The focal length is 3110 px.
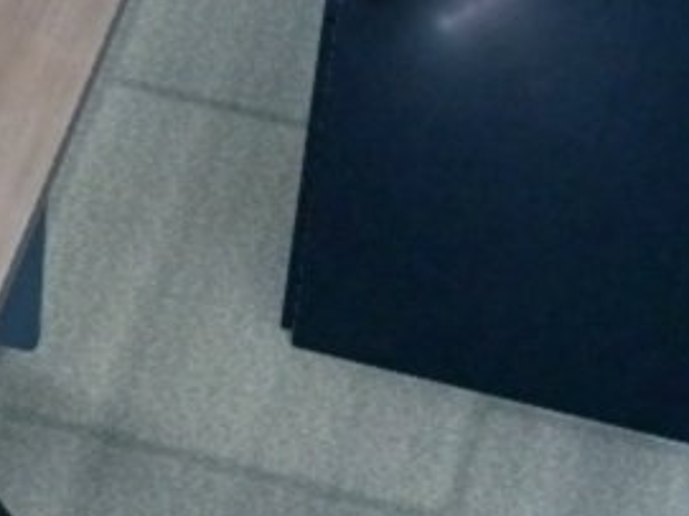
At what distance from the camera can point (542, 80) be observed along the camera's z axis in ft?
9.575

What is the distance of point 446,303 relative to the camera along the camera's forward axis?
10.386ft

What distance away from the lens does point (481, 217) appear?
10.059 feet

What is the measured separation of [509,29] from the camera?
2.882 metres

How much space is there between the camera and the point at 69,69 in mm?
2304

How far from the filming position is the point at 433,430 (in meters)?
3.213

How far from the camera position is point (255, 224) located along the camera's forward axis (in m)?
3.382

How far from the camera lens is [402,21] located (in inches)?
114.37

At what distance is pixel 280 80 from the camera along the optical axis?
3.538 m
